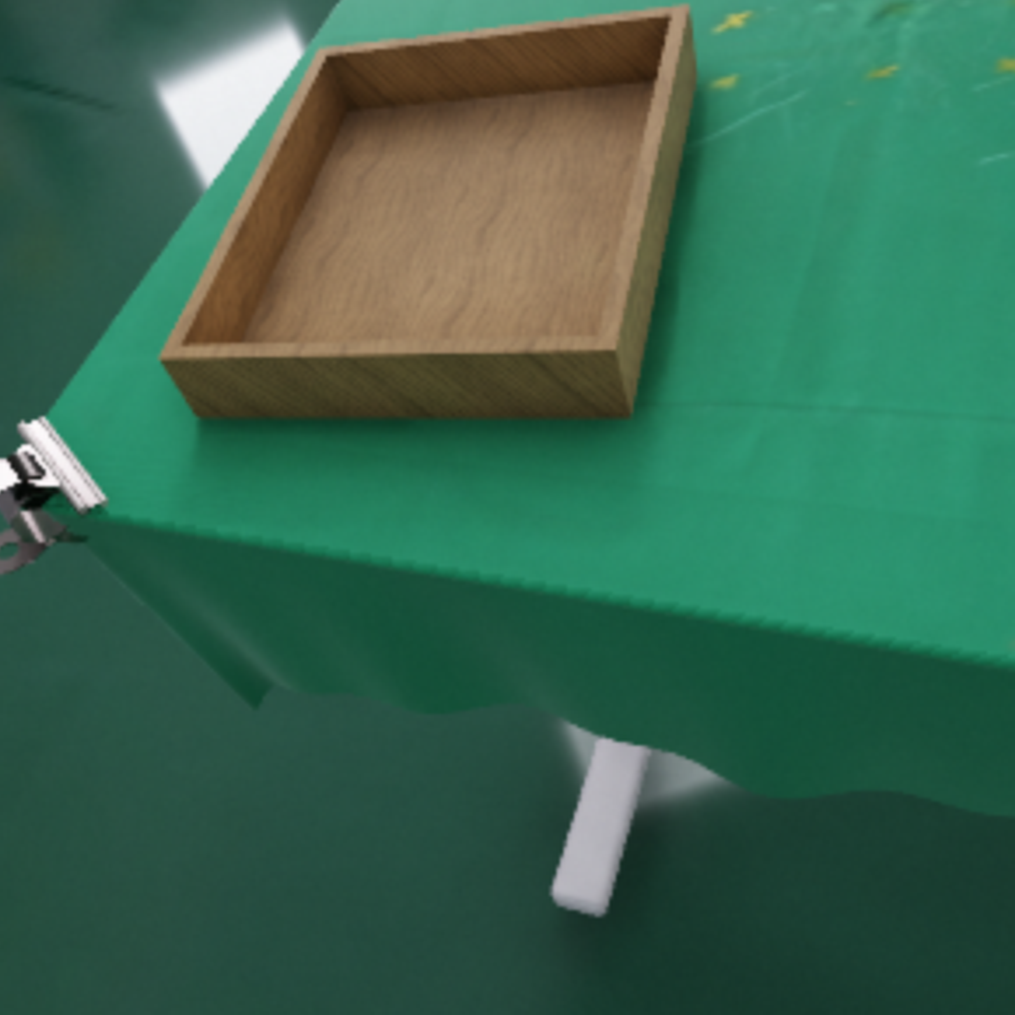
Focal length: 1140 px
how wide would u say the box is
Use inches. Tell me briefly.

Best guess: 8 in.

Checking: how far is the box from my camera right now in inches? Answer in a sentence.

The depth is 23 in.

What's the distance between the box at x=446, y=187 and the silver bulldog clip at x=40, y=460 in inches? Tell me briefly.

Just about 9 in.

